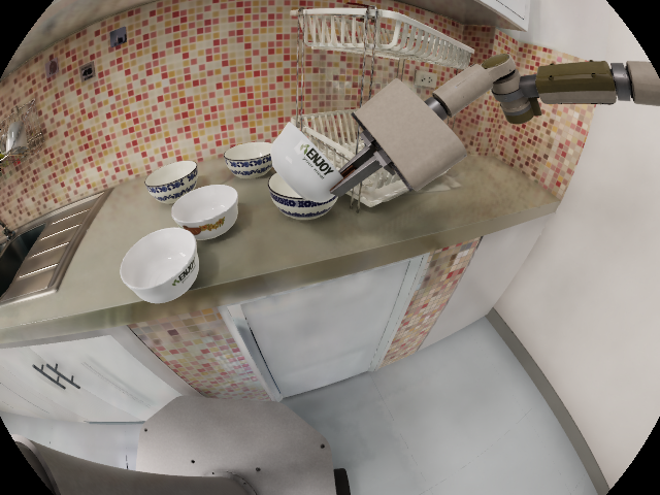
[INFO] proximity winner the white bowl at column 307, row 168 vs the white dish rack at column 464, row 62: The white bowl
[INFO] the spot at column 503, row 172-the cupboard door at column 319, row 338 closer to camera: The cupboard door at column 319, row 338
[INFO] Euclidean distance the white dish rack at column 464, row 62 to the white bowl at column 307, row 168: 55.3 cm
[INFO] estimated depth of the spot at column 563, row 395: 72.1 cm
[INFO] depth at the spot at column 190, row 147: 73.6 cm
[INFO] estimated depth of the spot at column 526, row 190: 74.0 cm
